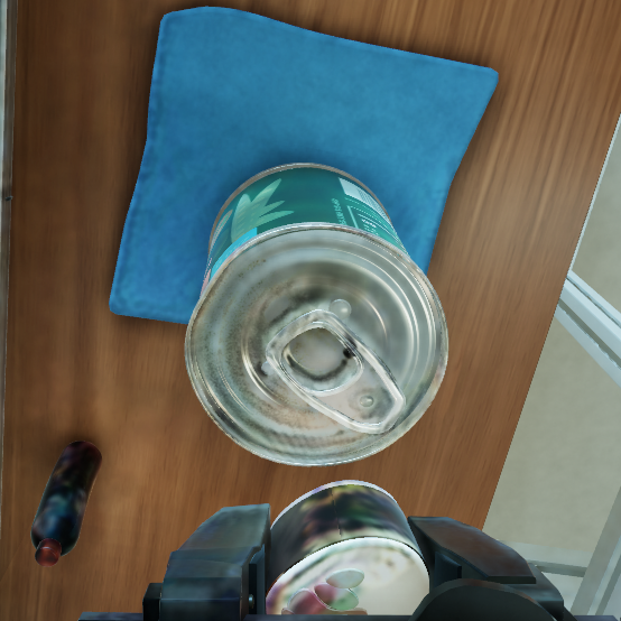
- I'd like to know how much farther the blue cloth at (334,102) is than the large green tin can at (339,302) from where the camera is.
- 6.0 centimeters.
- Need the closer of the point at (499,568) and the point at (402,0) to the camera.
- The point at (499,568).
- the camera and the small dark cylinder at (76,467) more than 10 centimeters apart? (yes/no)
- Yes.
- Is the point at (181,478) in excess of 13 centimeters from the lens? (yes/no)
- Yes.
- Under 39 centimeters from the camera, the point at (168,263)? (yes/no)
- Yes.
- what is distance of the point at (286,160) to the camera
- 26.5 centimeters.
